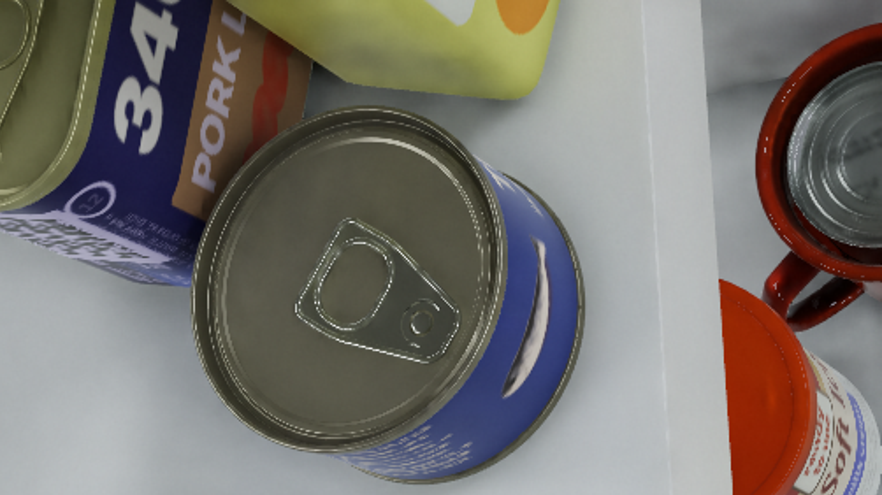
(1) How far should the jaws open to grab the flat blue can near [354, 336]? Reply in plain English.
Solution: Maybe 7.8 cm.
